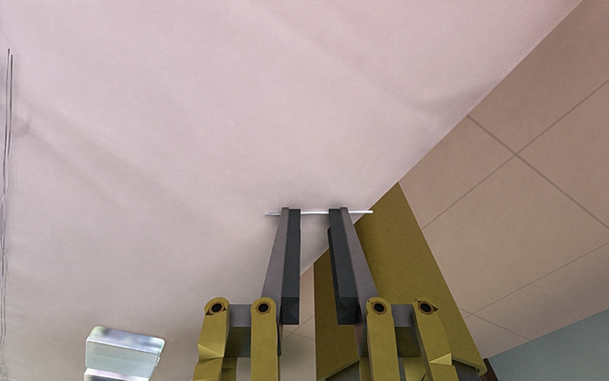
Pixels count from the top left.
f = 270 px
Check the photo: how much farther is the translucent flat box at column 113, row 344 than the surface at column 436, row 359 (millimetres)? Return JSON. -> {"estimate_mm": 173}
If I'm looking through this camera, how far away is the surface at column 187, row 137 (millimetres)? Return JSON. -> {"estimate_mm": 146}
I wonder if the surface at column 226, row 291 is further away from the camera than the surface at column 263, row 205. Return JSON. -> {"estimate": true}
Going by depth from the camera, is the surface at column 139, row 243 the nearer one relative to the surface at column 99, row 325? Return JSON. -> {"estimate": true}
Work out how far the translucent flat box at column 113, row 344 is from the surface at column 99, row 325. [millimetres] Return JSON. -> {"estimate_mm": 26}
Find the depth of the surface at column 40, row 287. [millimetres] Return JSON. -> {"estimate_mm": 230}
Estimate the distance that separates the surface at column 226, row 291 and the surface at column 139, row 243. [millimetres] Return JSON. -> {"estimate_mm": 81}
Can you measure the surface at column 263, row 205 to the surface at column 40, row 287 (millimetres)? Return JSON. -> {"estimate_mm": 220}
